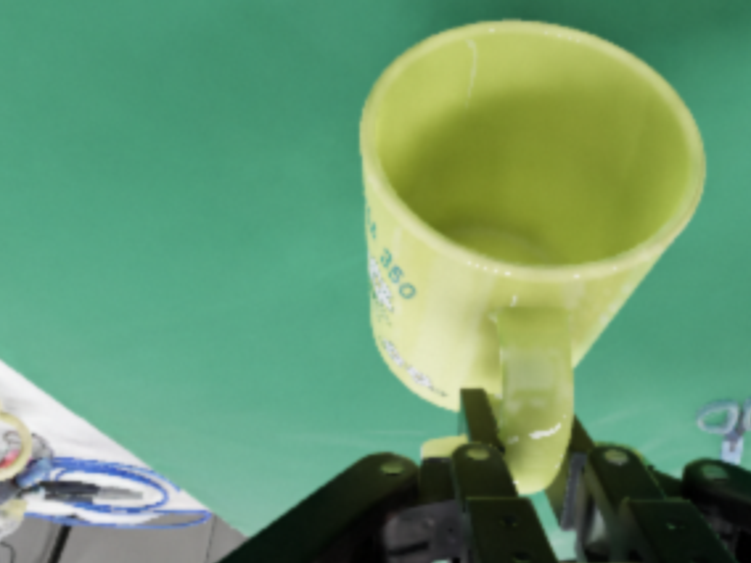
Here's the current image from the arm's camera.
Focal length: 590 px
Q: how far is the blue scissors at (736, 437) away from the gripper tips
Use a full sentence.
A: The distance separating the blue scissors at (736, 437) from the fingertips is 16.8 inches.
